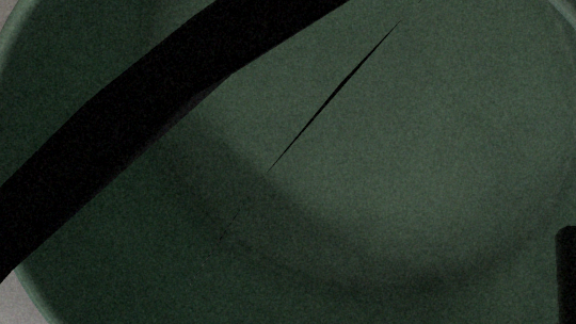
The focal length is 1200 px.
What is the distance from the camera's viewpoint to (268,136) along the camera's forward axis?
0.826 ft

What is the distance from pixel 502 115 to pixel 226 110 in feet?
0.187

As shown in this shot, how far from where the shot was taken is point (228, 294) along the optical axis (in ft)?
0.864

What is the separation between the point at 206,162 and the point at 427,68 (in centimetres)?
5.4

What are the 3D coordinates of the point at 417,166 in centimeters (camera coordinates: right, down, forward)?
(2.7, 0.1, 24.6)

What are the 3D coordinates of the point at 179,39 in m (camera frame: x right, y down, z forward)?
(-0.007, -0.008, 0.080)

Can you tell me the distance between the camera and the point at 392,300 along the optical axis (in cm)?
26.3

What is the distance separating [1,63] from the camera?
0.680 ft

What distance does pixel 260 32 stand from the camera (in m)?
0.078

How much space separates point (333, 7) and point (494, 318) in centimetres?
17.9

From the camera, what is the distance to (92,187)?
8.1cm

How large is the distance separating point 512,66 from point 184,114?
156 mm

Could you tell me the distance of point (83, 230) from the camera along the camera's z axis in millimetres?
245

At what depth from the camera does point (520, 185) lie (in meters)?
0.243

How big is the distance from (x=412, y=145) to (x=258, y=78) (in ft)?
0.111

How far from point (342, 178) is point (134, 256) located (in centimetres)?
4.6

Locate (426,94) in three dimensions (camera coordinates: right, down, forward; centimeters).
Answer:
(2.7, -1.3, 23.7)

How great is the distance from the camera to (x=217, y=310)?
0.261 meters
